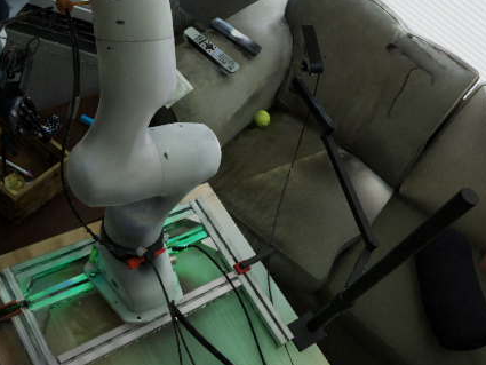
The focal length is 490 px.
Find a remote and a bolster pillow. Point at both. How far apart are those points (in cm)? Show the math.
Remote: pixel (208, 52), depth ≈ 156.4 cm
Bolster pillow: pixel (440, 280), depth ≈ 160.6 cm
Gap across the image ≈ 105.2 cm
Depth gap = 160.6 − 156.4 = 4.2 cm
Straight-line distance = √(gap across the image² + depth gap²) = √(105.2² + 4.2²) = 105.3 cm
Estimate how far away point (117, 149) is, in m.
0.711
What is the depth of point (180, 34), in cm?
268.0
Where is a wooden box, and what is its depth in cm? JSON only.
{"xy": [29, 156], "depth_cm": 133.2}
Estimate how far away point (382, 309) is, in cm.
163.1
